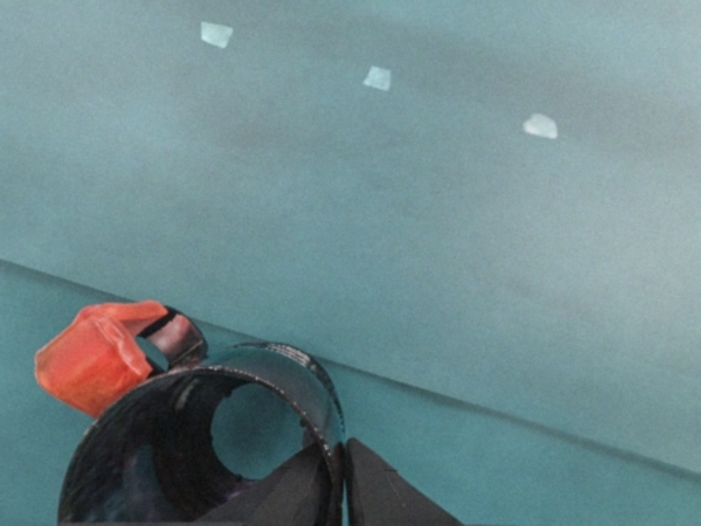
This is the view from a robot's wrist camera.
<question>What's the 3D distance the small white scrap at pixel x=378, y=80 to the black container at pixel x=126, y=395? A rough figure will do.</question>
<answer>0.18 m</answer>
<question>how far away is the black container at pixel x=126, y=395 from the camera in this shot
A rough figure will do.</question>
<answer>0.08 m</answer>
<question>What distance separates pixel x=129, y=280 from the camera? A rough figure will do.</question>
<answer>0.17 m</answer>
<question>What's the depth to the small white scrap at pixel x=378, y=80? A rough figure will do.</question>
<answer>0.18 m</answer>
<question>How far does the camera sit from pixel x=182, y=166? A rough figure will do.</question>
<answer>0.17 m</answer>
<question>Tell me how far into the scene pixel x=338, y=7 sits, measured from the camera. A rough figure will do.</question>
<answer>0.18 m</answer>
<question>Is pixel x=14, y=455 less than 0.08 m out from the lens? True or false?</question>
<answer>False</answer>
